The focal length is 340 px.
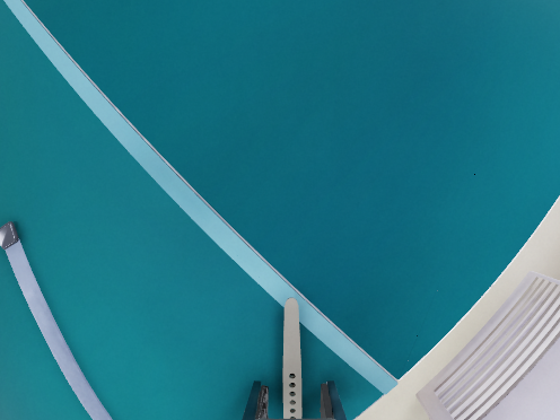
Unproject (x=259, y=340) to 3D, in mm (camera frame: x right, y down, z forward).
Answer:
(-11, 67, 168)

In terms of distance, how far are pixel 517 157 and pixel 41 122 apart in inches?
10.86

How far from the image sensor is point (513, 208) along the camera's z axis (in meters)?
0.160

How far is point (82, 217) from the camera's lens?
0.554 ft

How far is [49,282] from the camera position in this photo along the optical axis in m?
0.172

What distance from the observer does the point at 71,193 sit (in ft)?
0.553

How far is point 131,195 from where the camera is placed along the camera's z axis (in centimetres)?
16.7

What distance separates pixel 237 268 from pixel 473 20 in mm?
191

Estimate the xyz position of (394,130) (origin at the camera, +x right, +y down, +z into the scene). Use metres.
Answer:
(0.056, -0.040, 0.161)

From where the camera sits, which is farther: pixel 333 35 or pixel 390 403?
pixel 390 403

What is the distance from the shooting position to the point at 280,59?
0.161 meters

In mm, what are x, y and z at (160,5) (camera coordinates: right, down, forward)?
(-67, -114, 162)

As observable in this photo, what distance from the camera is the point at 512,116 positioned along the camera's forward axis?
0.516ft

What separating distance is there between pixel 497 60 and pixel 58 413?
362 millimetres

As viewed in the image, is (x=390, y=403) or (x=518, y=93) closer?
(x=518, y=93)

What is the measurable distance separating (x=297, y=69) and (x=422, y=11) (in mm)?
80

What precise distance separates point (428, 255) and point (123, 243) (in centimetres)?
15.8

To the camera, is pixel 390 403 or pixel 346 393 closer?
pixel 346 393

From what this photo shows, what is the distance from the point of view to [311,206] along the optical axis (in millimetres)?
164

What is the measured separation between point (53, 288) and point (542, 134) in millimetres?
303

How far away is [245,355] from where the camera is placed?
16.9 cm
